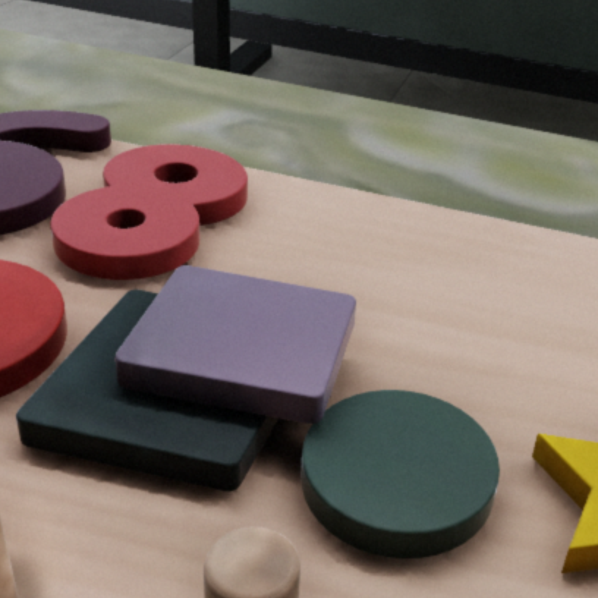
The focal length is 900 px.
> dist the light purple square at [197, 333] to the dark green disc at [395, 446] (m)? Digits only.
0.039
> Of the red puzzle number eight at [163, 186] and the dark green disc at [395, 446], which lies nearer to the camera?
dark green disc
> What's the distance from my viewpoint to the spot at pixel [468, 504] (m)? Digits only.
0.132
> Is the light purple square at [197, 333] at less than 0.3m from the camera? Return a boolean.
true
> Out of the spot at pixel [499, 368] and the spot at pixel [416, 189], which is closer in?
spot at pixel [499, 368]
